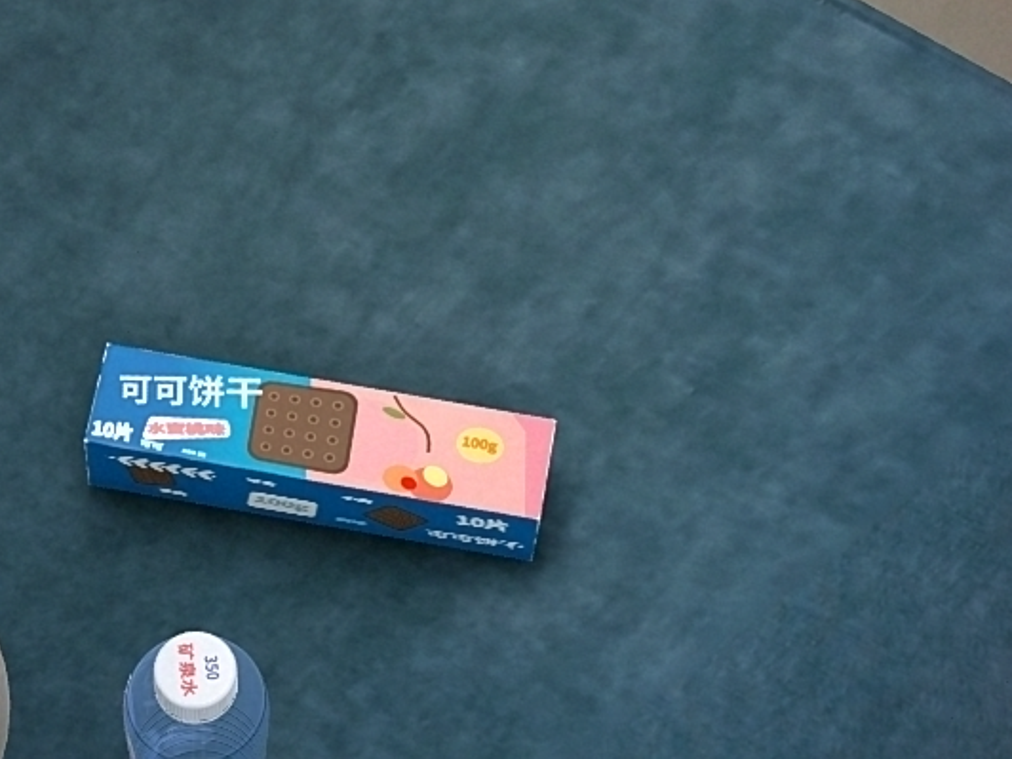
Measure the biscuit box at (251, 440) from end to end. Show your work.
Actual span ≈ 20.5 cm
Edge pixels: (91, 413), (545, 490)
Span in pixels = √((545 - 91)² + (490 - 413)²) = 460 px
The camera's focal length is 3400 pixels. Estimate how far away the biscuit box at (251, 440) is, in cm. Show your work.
Depth = focal length · actual span / span in pixels = 3400 · 20.5 / 460 = 151.5 cm
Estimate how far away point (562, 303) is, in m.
1.606
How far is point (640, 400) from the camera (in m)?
1.585
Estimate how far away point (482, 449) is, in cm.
151.7
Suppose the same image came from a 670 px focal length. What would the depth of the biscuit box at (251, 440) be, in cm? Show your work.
Depth = focal length · actual span / span in pixels = 670 · 20.5 / 460 = 29.9 cm
